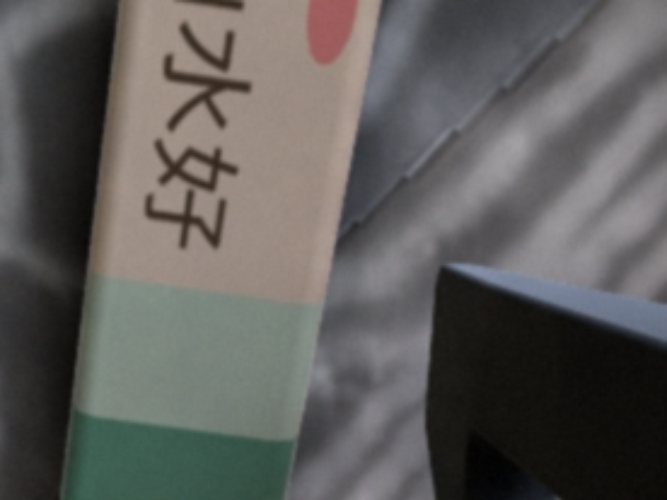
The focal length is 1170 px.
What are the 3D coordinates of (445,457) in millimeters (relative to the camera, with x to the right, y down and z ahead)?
(8, 15, 85)

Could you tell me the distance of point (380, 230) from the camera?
0.355ft

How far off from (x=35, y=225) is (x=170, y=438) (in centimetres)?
2.3

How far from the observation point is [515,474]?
7.9 centimetres

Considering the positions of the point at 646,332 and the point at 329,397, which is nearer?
the point at 646,332

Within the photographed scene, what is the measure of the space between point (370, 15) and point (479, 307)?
0.095ft

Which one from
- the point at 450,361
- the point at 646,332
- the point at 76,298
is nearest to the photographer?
the point at 646,332

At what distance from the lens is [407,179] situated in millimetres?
107

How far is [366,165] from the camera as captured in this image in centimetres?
10.6

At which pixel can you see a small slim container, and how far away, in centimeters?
[177,269], 9.6 centimeters

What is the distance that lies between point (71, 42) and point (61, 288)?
0.075 feet

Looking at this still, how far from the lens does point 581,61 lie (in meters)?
0.105

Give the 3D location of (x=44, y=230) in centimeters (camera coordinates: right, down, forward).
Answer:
(-2.6, -0.2, 10.5)

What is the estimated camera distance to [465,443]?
0.079 meters

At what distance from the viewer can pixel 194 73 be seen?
0.091 meters

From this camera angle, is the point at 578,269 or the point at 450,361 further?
the point at 578,269

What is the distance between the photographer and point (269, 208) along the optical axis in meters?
0.096

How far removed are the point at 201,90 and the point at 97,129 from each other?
0.60 inches
